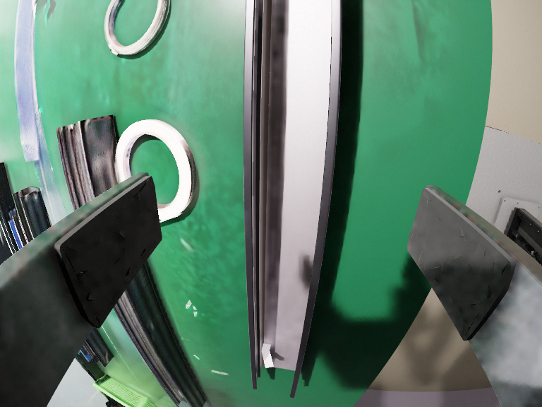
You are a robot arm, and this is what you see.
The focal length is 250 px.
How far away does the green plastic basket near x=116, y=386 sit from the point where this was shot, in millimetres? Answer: 637 millimetres
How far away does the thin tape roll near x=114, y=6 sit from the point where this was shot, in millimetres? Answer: 175 millimetres
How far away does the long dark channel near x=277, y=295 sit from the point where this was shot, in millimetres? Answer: 253 millimetres
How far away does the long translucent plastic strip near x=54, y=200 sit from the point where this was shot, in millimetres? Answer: 325 millimetres
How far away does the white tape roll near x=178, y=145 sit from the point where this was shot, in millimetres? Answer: 212 millimetres
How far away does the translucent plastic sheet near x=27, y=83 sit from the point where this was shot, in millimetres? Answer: 253 millimetres
